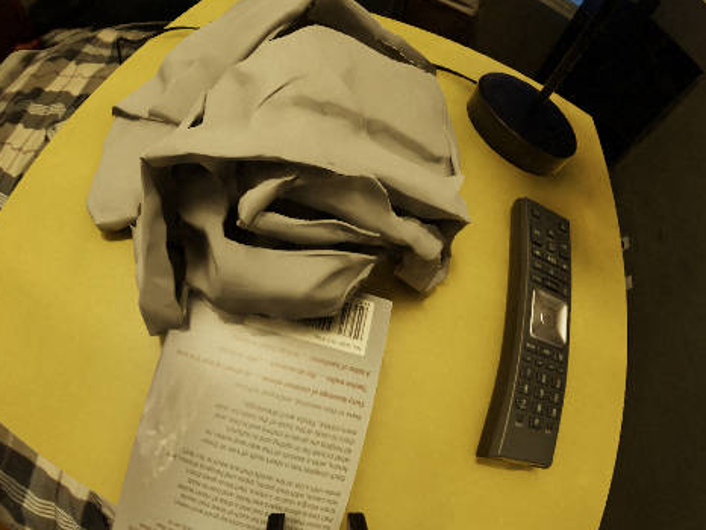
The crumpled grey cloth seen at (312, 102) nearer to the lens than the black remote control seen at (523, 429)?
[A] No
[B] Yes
[B]
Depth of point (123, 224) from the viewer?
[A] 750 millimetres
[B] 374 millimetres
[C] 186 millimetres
[C]
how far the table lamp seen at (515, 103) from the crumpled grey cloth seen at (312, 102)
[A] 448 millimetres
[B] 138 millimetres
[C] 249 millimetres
[C]
